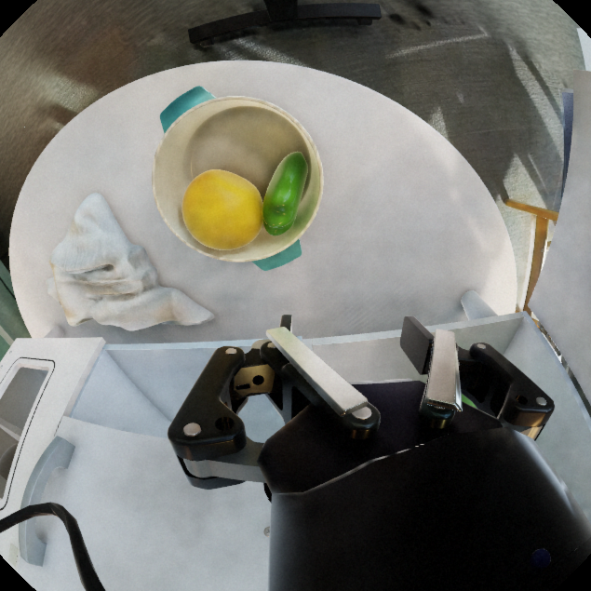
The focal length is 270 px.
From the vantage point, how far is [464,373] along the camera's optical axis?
11.2 centimetres

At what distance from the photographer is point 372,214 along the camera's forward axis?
0.247 metres

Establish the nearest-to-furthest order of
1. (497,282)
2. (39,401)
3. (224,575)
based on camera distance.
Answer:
(224,575) → (39,401) → (497,282)

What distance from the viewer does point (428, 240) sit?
26.2 cm

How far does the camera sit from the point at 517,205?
84.7cm

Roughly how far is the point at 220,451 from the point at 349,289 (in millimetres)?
256

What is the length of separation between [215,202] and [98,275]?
16.9cm

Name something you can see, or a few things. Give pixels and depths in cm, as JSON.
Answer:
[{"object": "cloth", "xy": [124, 297], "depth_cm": 26.1}, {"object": "green toy vegetable", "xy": [293, 175], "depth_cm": 18.2}, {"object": "yellow toy food", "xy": [232, 208], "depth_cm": 18.0}]

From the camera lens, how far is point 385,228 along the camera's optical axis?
0.256 meters

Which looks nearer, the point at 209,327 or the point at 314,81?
the point at 314,81

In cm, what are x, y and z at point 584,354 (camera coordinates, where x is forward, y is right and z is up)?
(13.8, 25.8, -5.2)

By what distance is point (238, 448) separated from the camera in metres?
0.070

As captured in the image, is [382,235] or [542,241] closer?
[382,235]

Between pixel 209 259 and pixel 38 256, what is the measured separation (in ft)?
0.946

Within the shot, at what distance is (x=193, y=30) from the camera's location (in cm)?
49.1

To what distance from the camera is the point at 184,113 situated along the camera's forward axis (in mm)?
138

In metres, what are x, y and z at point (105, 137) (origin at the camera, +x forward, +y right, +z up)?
(0.188, -0.187, 0.156)

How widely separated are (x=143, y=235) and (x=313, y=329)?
234 mm
